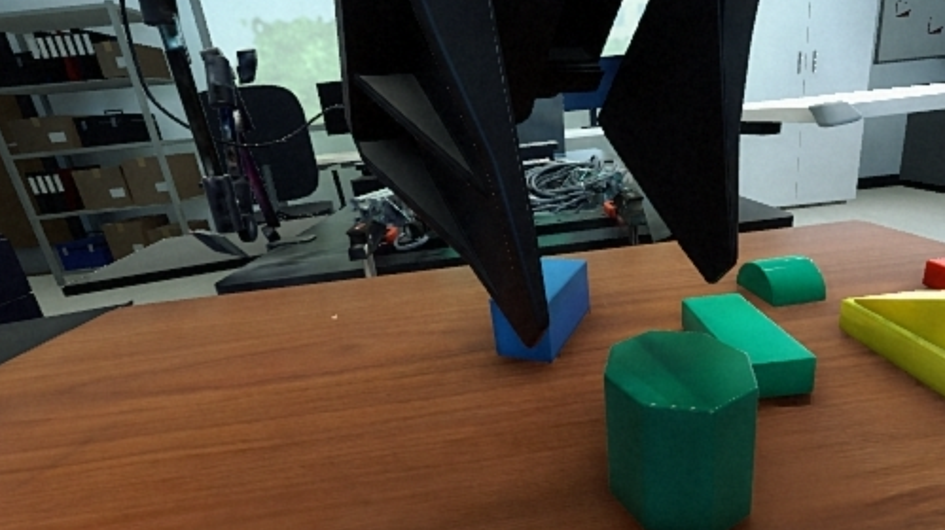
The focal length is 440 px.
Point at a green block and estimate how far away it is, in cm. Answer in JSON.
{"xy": [682, 453], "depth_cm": 10.5}
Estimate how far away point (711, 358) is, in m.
0.119
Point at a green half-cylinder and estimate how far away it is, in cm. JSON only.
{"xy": [792, 288], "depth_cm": 22.9}
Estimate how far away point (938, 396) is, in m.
0.155
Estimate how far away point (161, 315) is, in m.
0.307
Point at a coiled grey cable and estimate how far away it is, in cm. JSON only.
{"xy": [582, 188], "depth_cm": 52.3}
